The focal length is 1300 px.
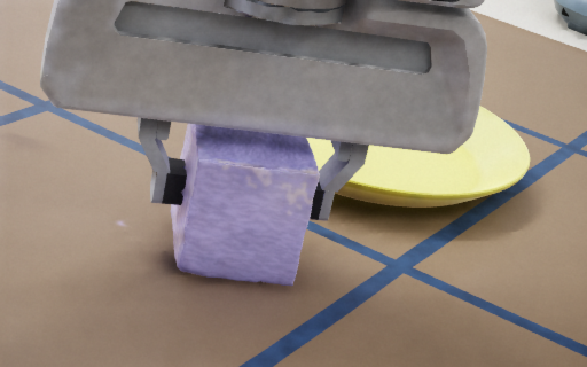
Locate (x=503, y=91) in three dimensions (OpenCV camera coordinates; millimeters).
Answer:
(151, -66, 931)

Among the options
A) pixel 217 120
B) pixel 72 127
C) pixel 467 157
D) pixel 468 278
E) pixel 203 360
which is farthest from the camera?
pixel 467 157

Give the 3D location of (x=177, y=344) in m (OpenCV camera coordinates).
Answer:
(-0.050, 0.069, 0.553)

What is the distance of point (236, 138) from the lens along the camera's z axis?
60.8 cm

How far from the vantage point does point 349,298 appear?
61.6cm

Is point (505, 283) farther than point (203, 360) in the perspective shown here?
Yes

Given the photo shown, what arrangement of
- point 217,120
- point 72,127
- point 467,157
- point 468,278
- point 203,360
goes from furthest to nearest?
point 467,157 → point 72,127 → point 468,278 → point 217,120 → point 203,360

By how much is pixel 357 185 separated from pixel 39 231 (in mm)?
170

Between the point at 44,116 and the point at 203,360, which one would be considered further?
the point at 44,116

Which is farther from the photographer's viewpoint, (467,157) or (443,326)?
(467,157)

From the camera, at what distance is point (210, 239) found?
1.964 feet

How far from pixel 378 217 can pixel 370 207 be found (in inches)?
0.47

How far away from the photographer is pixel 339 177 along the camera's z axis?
2.027 feet

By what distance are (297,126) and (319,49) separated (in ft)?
0.12

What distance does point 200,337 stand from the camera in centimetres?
56.1

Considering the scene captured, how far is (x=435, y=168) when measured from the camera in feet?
2.52

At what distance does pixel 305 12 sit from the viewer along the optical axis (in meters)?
0.56

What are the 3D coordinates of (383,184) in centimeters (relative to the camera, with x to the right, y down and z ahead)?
(5.1, 0.0, 73.4)

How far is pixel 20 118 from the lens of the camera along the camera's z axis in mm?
730

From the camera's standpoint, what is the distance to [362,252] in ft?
2.17

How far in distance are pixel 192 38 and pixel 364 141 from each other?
0.310 ft

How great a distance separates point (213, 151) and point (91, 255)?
7.8 centimetres

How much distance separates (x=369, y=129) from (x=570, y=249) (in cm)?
17.5
